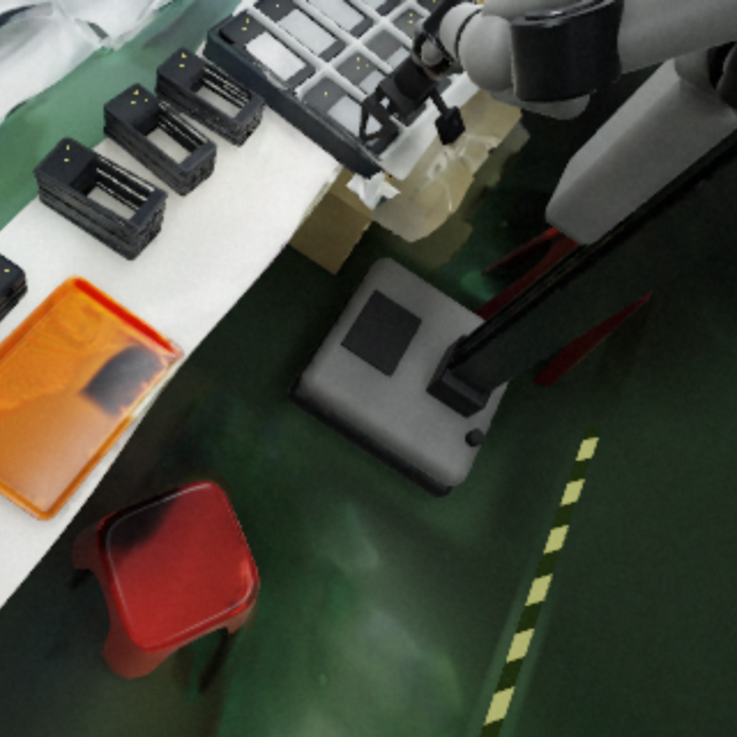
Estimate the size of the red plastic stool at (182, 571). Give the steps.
Real size ≈ 25.2 cm
Edge pixels: (106, 602), (248, 545)
Apparent size = √((248 - 106)² + (602 - 545)²) = 153 px
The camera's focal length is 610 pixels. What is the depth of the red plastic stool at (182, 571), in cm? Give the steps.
Distance from the camera = focal length × real size / apparent size = 610 × 25.2 / 153 = 100.5 cm
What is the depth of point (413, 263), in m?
1.91
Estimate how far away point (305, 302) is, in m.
1.76
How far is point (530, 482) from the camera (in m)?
1.72
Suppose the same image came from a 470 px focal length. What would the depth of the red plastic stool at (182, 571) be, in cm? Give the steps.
Distance from the camera = focal length × real size / apparent size = 470 × 25.2 / 153 = 77.4 cm
